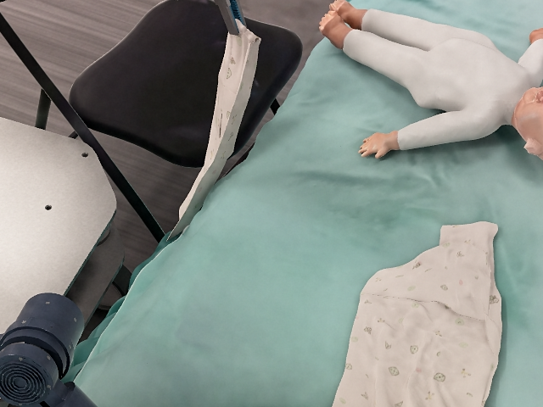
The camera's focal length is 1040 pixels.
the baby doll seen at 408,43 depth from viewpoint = 1.7 m
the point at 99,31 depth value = 2.8 m
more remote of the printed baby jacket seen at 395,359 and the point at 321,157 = the point at 321,157
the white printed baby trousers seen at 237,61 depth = 1.6 m
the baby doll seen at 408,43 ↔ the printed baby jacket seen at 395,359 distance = 0.6 m
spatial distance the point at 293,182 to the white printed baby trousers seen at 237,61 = 0.2 m
